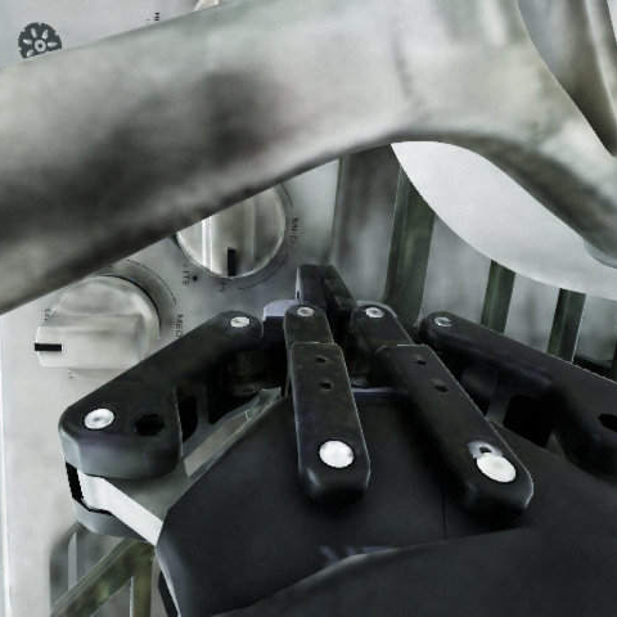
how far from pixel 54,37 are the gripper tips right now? 139 mm
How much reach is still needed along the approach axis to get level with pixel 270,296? 24 mm
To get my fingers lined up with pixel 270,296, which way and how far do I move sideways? 14 mm to the left
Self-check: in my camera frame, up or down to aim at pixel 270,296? down
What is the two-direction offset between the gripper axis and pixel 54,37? 98 mm to the left, 84 mm up
